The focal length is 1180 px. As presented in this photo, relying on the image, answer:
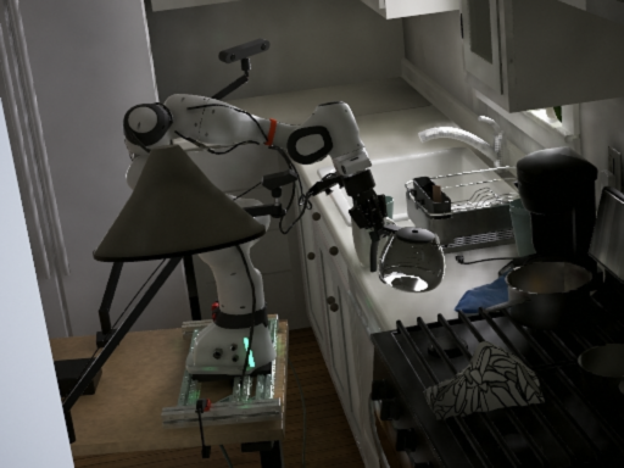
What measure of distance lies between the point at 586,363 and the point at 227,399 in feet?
2.83

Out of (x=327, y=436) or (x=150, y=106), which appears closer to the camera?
(x=150, y=106)

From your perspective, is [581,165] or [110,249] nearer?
[110,249]

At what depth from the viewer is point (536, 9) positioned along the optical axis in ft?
8.68

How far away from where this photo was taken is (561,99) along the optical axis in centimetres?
272.4

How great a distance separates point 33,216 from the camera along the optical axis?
4440mm

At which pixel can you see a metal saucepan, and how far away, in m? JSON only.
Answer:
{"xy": [560, 285], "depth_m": 2.731}

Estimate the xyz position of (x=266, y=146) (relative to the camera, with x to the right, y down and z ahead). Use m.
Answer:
(-0.184, -0.351, 4.756)

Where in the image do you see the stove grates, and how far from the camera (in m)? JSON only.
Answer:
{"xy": [569, 455], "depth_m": 2.107}

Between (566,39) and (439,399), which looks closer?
(439,399)

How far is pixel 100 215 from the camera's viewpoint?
4.54 metres

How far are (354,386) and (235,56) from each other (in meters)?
1.23

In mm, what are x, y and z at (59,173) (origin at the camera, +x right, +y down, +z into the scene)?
(-956, -228, 4459)

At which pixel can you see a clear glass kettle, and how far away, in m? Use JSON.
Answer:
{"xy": [410, 248], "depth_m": 2.791}

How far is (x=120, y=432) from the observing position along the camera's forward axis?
271.8cm

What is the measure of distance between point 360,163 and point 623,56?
25.78 inches

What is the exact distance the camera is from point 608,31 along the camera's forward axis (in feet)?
8.82

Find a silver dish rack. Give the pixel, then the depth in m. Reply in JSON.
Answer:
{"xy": [468, 218], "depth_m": 3.173}

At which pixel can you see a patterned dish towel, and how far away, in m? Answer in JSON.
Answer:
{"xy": [495, 374], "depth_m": 2.292}

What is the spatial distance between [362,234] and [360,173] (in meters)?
0.31

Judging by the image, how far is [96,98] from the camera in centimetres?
438.9

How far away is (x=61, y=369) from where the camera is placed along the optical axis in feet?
9.65
